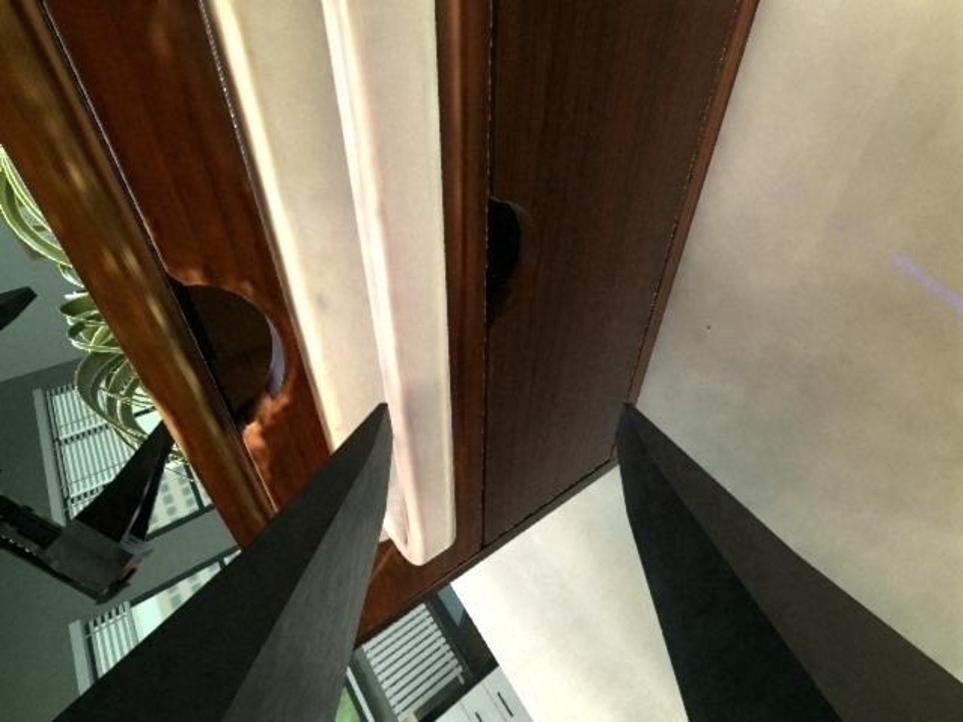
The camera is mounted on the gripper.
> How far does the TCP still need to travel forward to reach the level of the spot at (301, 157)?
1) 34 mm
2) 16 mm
1)
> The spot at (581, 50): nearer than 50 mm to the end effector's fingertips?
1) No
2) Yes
1)
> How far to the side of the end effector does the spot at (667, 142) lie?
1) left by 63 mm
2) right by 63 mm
2)
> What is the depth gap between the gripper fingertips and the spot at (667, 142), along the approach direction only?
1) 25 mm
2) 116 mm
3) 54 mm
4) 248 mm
2)
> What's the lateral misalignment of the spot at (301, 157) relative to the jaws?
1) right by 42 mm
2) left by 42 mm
2)
